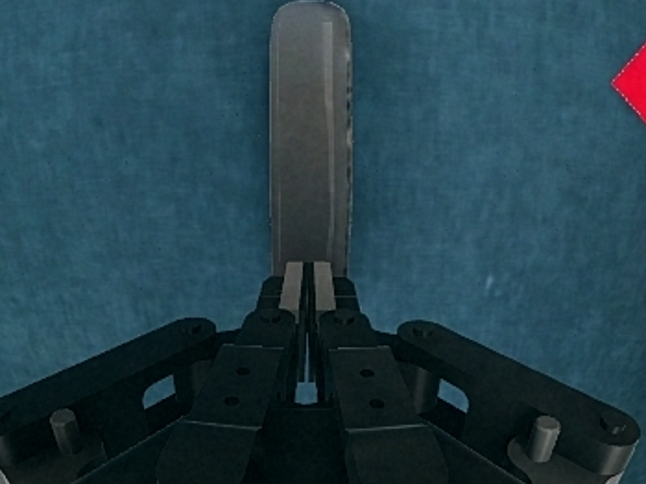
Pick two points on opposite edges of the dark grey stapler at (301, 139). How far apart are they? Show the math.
Actual size ≈ 2.7 cm
Opposite edges: (269, 139), (352, 139)
Size in the image = 352 − 269 = 83 px
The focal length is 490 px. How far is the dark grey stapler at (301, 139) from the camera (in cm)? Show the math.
Depth = focal length × actual size ÷ size in the image = 490 × 2.7 ÷ 83 = 15.9 cm
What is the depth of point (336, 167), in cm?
15.8
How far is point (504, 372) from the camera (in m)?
0.093
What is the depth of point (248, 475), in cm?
6.0
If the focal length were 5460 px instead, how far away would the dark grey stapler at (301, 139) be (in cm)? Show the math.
Depth = focal length × actual size ÷ size in the image = 5460 × 2.7 ÷ 83 = 177.6 cm
